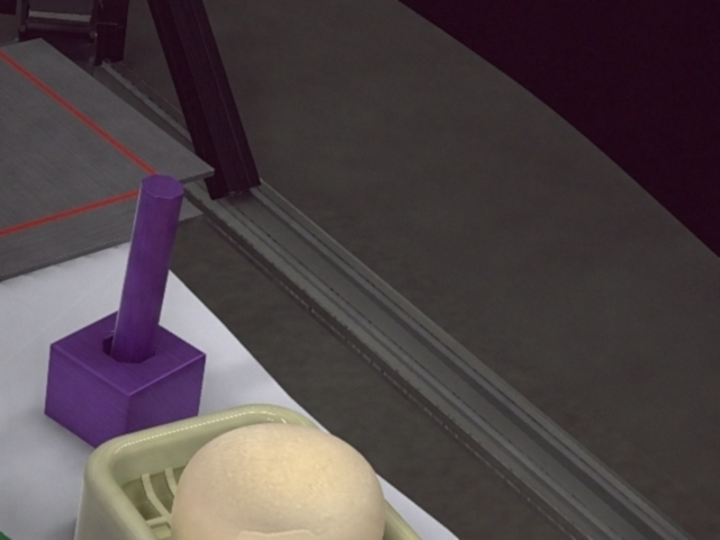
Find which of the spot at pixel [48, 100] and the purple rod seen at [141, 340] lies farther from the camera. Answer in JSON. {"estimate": "spot at pixel [48, 100]"}
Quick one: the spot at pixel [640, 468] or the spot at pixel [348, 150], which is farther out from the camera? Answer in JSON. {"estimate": "spot at pixel [348, 150]"}
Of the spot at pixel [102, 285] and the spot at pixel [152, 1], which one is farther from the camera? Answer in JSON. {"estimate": "spot at pixel [152, 1]"}
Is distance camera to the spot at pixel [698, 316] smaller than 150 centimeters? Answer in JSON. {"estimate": false}
